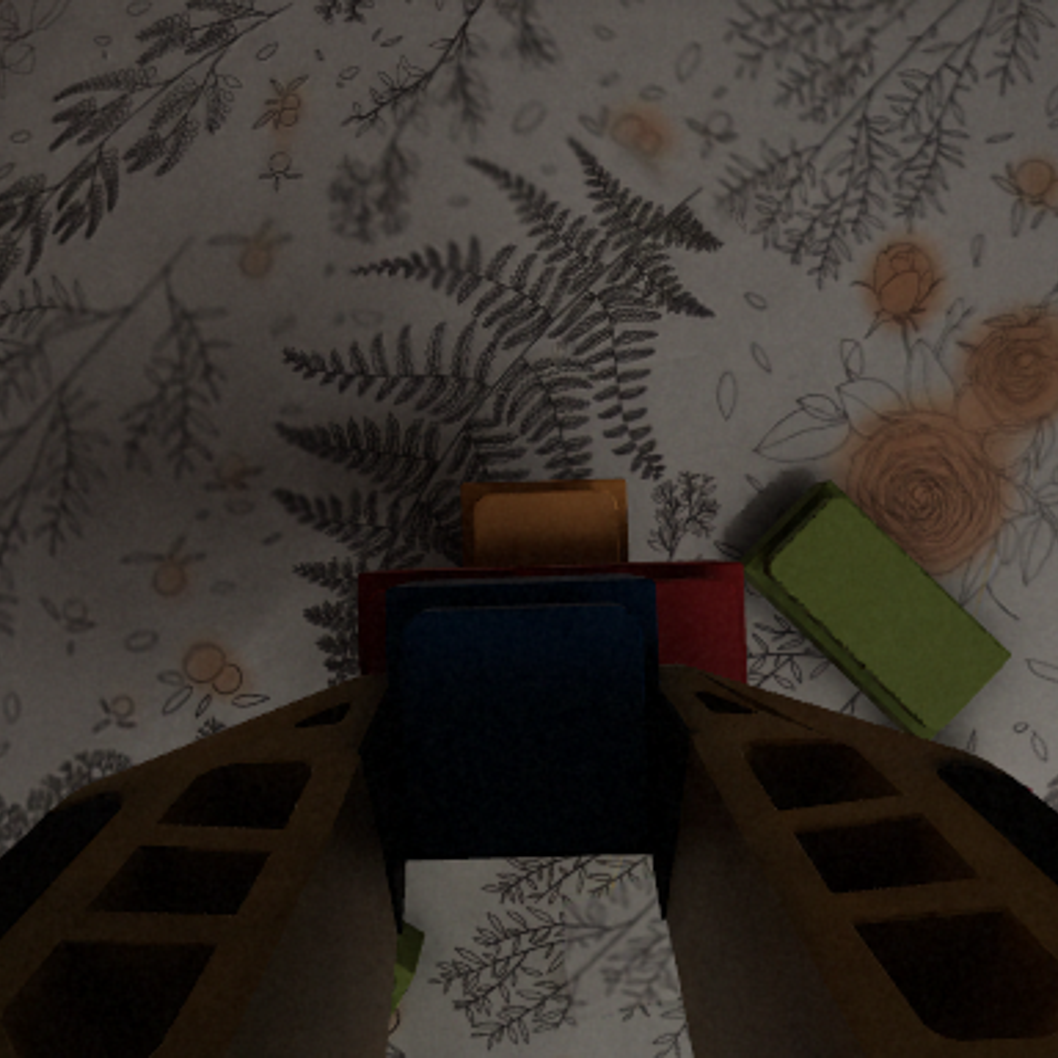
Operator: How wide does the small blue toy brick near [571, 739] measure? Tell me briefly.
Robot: Somewhere near 3.1 centimeters.
